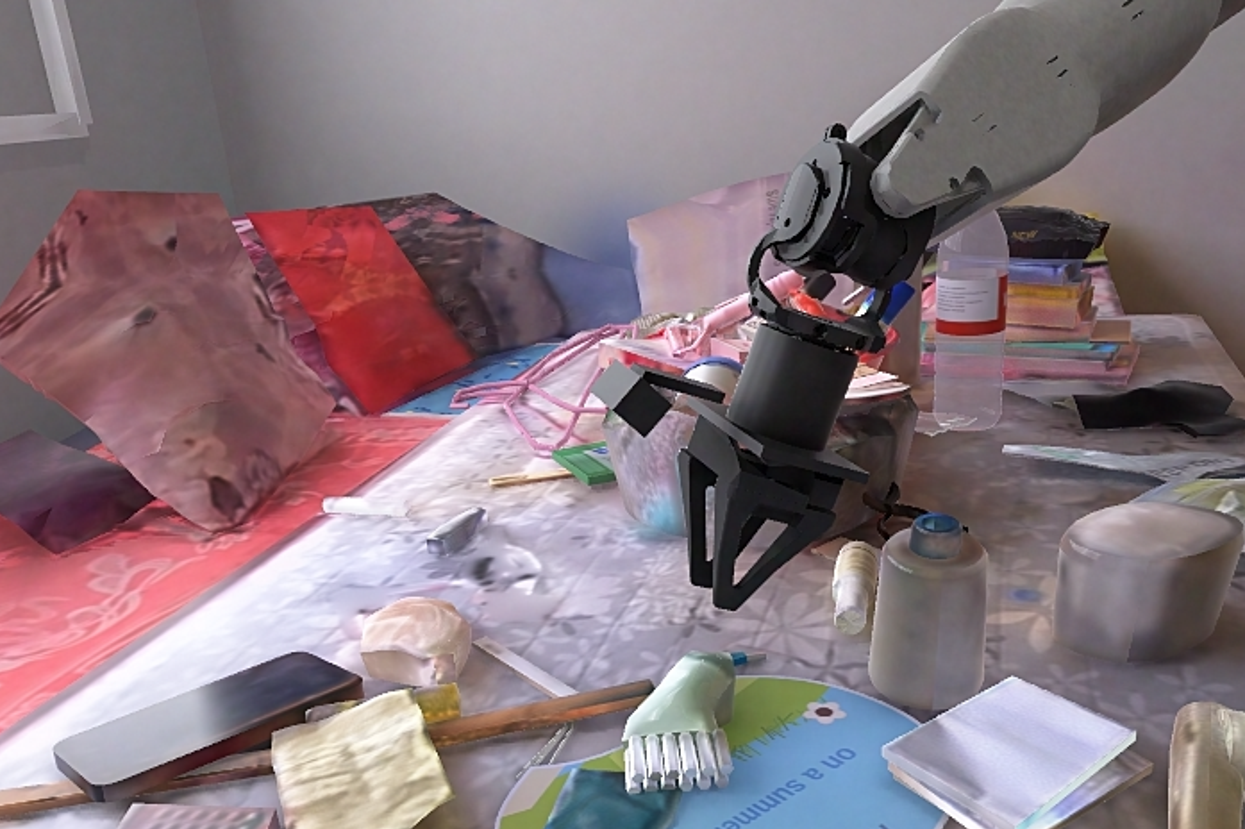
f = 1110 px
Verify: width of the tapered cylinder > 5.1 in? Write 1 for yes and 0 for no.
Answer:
0
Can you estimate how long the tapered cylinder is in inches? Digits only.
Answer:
4.2
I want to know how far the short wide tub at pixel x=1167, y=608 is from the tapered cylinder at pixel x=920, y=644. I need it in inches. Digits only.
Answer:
6.1
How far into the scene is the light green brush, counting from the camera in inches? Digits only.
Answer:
22.2
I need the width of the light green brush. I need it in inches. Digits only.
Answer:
2.2
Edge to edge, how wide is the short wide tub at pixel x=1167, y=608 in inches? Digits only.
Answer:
3.7
